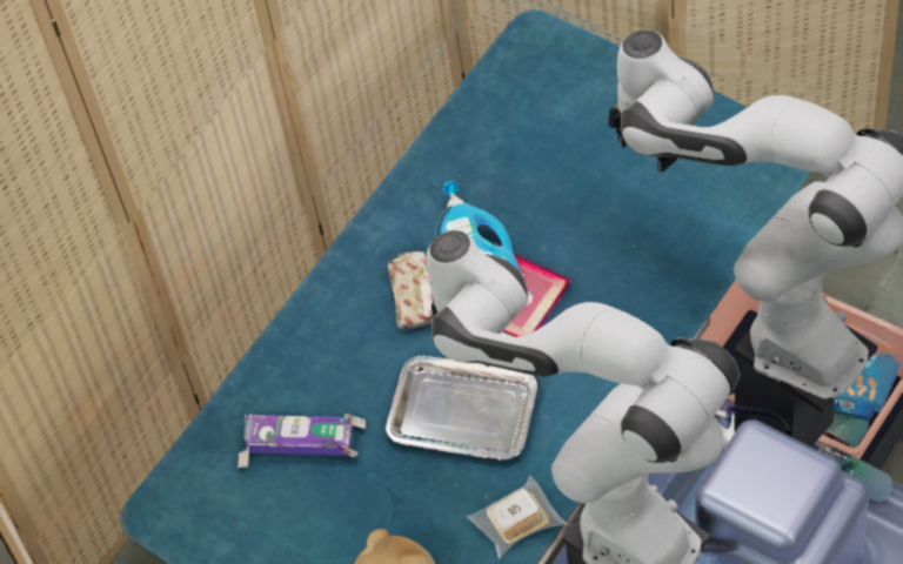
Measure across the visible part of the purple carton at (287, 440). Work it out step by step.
Real span ~ 20.0 cm
Opposite edges: (244, 441), (352, 439)
Span in the image = sqrt((352 - 244)**2 + (441 - 439)**2) = 108 px
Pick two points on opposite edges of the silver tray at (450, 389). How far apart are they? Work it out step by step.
Real span ~ 26.3 cm
Opposite edges: (393, 396), (531, 418)
Span in the image = sqrt((531 - 393)**2 + (418 - 396)**2) = 140 px
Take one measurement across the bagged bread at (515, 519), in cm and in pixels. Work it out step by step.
Real span ~ 12.9 cm
Opposite edges: (489, 537), (547, 499)
Span in the image = sqrt((547 - 489)**2 + (537 - 499)**2) = 69 px
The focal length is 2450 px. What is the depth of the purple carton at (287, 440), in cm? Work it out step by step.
Distance = focal length * real span / span in the image = 2450 * 20.0 / 108 = 453.7 cm
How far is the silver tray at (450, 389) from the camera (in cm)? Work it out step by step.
Distance = focal length * real span / span in the image = 2450 * 26.3 / 140 = 460.2 cm
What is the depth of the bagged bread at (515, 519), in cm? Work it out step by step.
Distance = focal length * real span / span in the image = 2450 * 12.9 / 69 = 458.0 cm
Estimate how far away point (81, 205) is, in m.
4.48
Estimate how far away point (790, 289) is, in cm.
426.3
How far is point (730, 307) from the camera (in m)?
5.24
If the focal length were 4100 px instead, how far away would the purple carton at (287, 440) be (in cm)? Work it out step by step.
Distance = focal length * real span / span in the image = 4100 * 20.0 / 108 = 759.3 cm
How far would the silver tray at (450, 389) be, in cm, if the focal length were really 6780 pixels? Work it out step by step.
Distance = focal length * real span / span in the image = 6780 * 26.3 / 140 = 1273.7 cm
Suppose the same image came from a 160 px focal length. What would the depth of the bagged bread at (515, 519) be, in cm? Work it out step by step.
Distance = focal length * real span / span in the image = 160 * 12.9 / 69 = 29.9 cm
